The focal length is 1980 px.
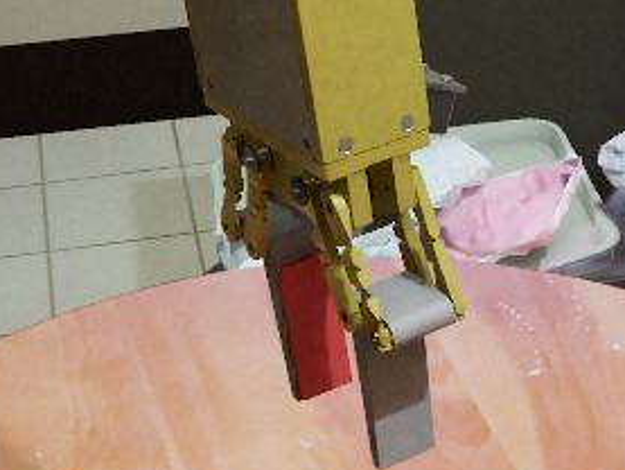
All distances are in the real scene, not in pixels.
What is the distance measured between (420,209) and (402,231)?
0.066 feet

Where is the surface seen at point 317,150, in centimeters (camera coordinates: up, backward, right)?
(2.7, -62.4, 0.1)

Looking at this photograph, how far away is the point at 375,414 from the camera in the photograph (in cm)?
67.9

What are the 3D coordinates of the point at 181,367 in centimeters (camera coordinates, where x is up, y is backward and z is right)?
(-7.2, -108.7, -7.1)

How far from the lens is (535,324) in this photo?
110.0 centimetres

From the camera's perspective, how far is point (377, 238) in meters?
1.20

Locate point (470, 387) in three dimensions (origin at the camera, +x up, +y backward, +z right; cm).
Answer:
(-8.1, -105.0, 8.4)

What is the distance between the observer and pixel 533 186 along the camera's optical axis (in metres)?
1.24

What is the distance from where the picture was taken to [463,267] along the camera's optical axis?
3.799 feet

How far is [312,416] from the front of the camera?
40.84 inches

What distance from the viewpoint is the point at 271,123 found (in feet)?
2.13

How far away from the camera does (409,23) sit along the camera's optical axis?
62.1 cm

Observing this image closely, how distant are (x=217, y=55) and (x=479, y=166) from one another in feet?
1.87

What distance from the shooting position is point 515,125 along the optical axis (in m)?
1.41

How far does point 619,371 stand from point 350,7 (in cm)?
49.1
